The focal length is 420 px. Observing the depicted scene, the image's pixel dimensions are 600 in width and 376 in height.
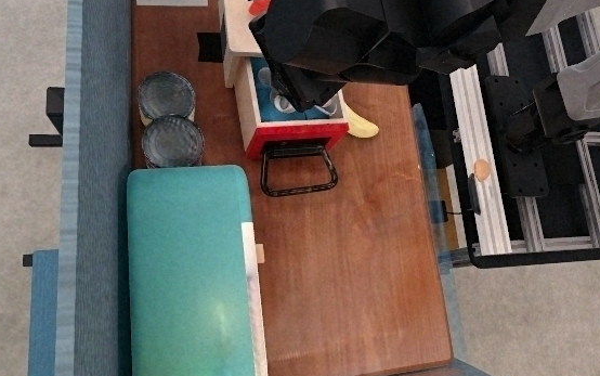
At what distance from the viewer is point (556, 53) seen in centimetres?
75.3

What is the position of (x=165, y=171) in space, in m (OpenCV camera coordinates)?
(-0.123, -0.015, 0.389)

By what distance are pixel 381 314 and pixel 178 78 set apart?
0.392 metres

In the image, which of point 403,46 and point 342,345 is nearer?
point 403,46

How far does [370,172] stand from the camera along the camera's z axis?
0.604 meters

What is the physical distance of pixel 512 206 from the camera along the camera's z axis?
69.1 cm

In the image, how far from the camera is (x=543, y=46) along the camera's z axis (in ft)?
2.639

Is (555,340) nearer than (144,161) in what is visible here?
No

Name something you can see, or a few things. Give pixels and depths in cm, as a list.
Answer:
- wooden drawer [281, 135]: 49.4 cm
- grey plush toy [281, 101]: 47.9 cm
- teal toy microwave [223, 345]: 35.1 cm

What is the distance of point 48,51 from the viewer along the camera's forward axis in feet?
3.906

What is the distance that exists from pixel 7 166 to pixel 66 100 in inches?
41.39

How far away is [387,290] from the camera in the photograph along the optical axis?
565 mm

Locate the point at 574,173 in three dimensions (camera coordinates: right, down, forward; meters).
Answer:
(0.453, -0.023, 0.698)

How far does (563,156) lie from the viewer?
0.701 m

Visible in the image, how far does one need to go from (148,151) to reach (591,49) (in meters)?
0.810

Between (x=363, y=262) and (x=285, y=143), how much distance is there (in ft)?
0.630

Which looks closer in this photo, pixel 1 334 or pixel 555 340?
pixel 1 334

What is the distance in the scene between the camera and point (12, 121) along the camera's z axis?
1.119m
